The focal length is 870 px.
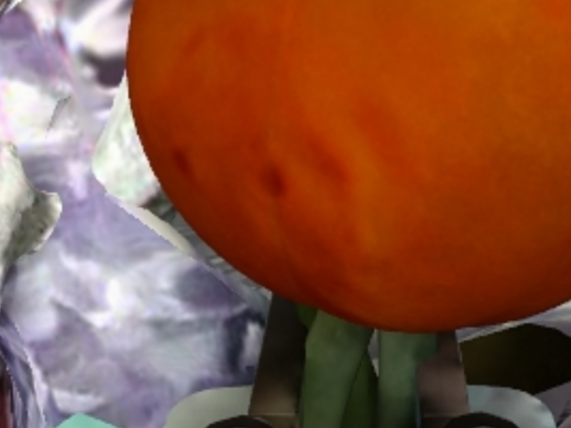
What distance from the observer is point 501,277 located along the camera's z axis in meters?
0.10

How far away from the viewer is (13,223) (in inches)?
6.11

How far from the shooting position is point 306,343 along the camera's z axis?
0.14 metres

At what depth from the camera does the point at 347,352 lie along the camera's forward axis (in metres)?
0.14

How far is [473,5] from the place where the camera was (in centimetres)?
8.9

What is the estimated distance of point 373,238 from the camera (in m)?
0.10

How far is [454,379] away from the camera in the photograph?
0.13m

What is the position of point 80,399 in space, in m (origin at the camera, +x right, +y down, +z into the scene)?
(-0.035, 0.032, 0.157)

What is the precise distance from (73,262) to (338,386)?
0.05 m

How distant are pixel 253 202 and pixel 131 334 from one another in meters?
0.06

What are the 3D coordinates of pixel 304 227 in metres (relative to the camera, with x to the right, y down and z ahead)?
(0.002, 0.002, 0.105)

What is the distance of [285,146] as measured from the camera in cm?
10.1
